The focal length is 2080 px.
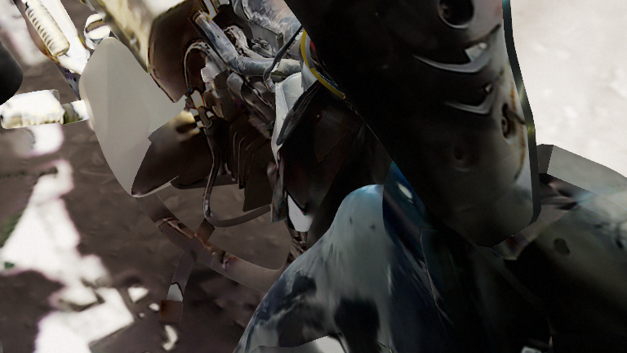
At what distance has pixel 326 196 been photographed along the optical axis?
176.7cm

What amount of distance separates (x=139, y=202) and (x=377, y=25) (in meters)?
0.734

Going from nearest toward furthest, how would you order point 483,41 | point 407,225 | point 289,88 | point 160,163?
1. point 483,41
2. point 407,225
3. point 289,88
4. point 160,163

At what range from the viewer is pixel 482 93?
151.9 centimetres

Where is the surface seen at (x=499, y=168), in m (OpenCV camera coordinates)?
(0.137, -0.006, 1.538)

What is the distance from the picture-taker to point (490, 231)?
1.560 metres

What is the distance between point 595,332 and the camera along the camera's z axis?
5.364 ft

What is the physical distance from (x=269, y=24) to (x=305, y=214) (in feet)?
0.735

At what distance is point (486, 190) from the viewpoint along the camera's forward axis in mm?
1548

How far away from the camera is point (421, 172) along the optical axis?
1.548 metres

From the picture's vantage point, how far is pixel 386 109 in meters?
1.529

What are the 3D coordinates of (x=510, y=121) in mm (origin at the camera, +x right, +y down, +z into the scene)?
(144, -40, 1521)

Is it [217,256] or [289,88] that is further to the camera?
[217,256]

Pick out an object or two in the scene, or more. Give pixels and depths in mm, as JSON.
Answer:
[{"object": "wires", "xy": [330, 87], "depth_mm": 1616}]

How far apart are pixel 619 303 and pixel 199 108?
0.593m

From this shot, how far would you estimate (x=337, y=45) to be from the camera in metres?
1.507

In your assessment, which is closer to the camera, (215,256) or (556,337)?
(556,337)

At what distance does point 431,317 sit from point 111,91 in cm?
56.1
